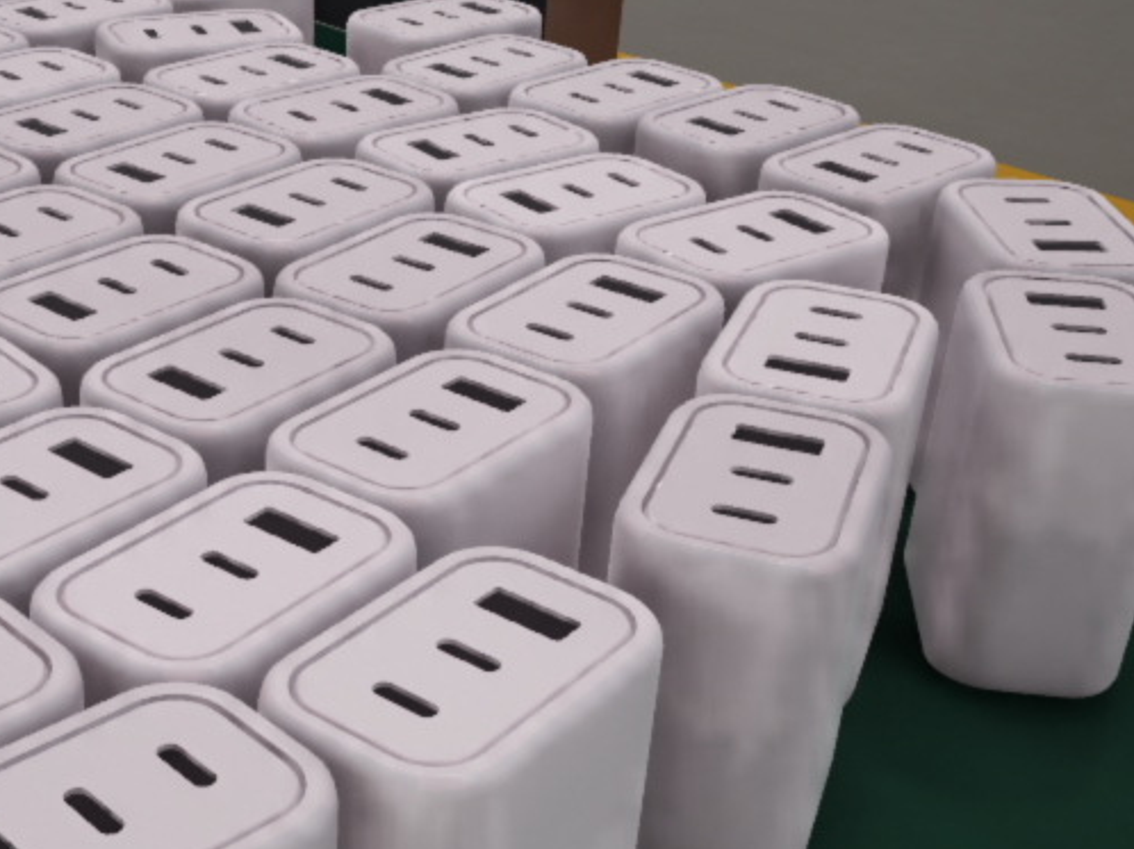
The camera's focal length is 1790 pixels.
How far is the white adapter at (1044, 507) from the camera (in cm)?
27.8
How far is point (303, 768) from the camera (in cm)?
17.1
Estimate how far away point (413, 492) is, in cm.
21.7
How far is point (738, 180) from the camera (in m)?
0.33
